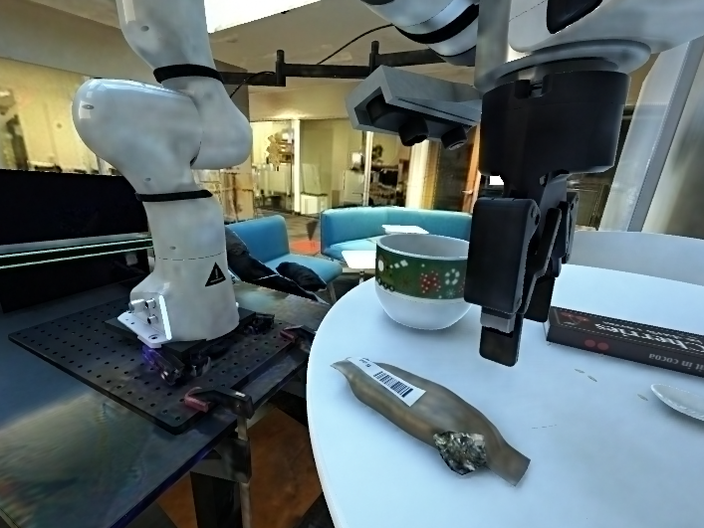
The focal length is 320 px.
range to the brown wrapped bar @ (x=481, y=441) (mm) = 196
range pixel (x=121, y=135) to the brown wrapped bar @ (x=481, y=441) (mm) = 493
extra camera distance pixel (x=14, y=246) compared to the dark long package @ (x=614, y=331) (mm) = 378
Euclidean the dark long package @ (x=614, y=331)–pixel (x=131, y=12) (mm) = 682
pixel (x=131, y=12) distance to camera (mm) = 415
